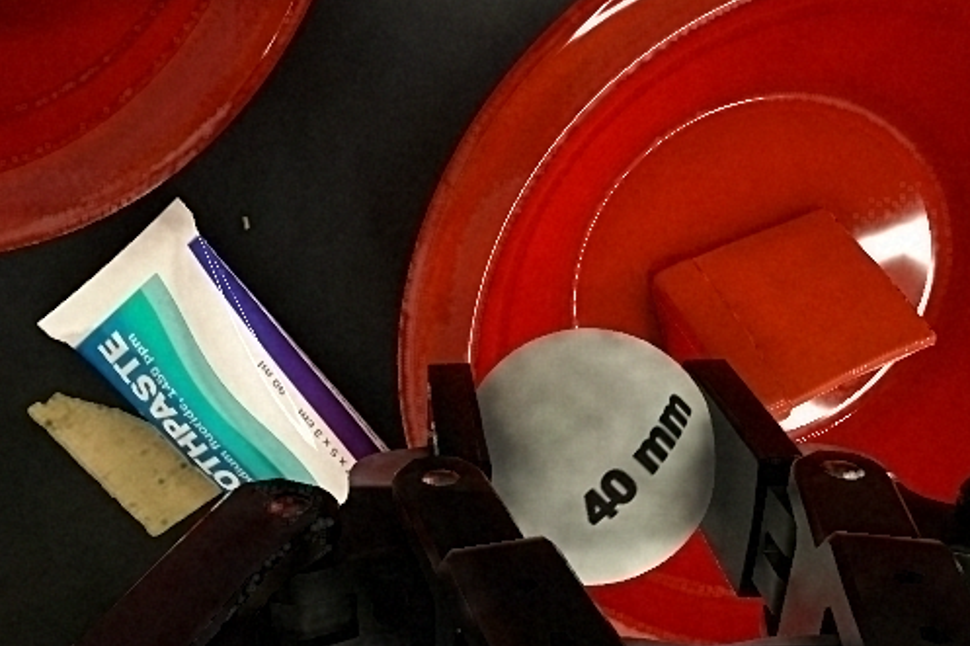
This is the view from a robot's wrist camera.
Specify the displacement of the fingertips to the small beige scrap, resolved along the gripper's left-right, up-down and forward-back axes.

left by 106 mm, down by 44 mm, forward by 86 mm

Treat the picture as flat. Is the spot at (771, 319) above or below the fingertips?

above

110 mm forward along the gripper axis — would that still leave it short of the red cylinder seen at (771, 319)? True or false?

false

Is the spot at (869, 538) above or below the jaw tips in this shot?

below

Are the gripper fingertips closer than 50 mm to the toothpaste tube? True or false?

false

